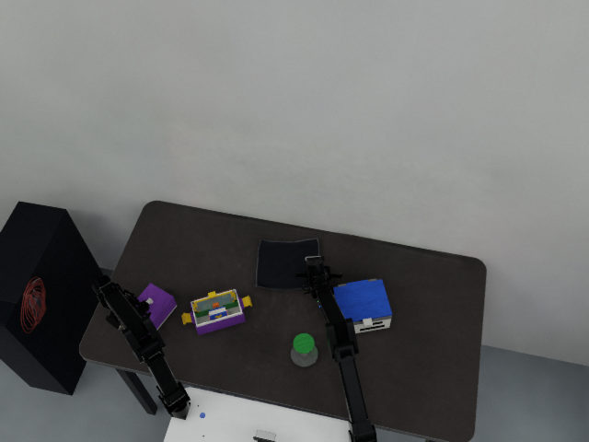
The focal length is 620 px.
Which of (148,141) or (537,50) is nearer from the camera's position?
(537,50)

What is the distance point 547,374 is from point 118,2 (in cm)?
241.8

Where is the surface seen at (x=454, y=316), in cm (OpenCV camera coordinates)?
(58.0, 34.6, 224.8)

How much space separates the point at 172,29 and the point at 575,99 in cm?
115.6

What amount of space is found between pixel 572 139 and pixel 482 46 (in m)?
0.428

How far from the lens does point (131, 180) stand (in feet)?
8.302

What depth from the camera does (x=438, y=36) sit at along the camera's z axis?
1624 mm

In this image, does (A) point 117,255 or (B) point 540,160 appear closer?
(B) point 540,160

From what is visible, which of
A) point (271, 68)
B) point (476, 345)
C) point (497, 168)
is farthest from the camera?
point (476, 345)

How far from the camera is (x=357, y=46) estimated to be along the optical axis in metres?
1.713

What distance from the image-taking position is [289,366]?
84.95 inches

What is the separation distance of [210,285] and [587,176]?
1.356 m

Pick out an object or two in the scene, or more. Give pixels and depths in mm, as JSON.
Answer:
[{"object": "case", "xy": [203, 328], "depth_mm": 2204}, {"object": "stand", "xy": [304, 357], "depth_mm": 2165}]

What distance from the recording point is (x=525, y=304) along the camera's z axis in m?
2.591

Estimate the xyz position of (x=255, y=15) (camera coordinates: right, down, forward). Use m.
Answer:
(-0.108, -0.568, 1.709)

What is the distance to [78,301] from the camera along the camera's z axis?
280.2 cm

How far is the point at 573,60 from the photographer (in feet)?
5.206

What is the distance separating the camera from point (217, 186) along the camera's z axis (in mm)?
2422
